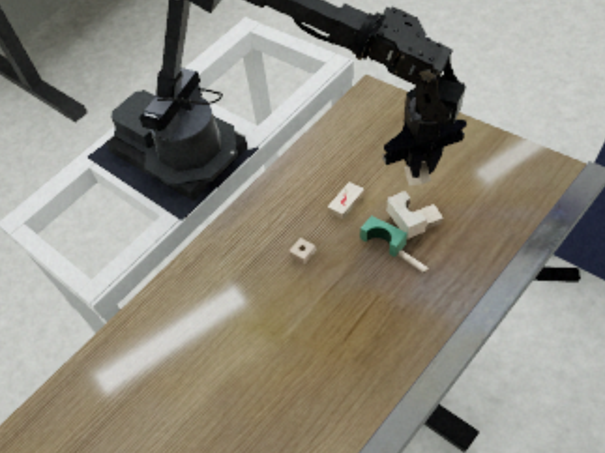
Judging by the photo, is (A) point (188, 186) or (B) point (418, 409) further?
(A) point (188, 186)

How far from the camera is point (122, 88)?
2329 millimetres

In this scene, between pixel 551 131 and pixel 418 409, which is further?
pixel 551 131

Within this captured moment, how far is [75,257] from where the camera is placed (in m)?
1.820

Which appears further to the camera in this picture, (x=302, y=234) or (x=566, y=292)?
(x=566, y=292)

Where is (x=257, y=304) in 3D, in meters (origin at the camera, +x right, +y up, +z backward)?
(-0.066, -0.112, -0.791)

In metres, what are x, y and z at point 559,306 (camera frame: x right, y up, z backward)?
(0.684, -0.221, -1.581)

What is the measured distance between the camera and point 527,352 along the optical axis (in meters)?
1.505

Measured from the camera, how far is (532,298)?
1601 millimetres

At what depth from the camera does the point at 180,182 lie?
2.937ft

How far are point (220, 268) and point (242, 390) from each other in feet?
0.653

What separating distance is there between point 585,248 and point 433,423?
0.632m

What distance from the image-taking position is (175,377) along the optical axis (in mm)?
731

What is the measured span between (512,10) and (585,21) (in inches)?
10.12

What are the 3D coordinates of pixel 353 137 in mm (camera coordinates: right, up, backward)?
(80, 144, -973)

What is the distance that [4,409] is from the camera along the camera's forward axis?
59.21 inches

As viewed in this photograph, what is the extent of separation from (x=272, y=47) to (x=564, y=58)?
1422mm

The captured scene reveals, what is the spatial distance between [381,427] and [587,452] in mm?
930

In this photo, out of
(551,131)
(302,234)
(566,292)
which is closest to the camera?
(302,234)

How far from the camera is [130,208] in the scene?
1.930m

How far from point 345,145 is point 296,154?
8.1 cm

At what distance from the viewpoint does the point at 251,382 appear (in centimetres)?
71.9

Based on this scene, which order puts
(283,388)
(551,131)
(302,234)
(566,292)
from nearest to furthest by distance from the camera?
1. (283,388)
2. (302,234)
3. (566,292)
4. (551,131)
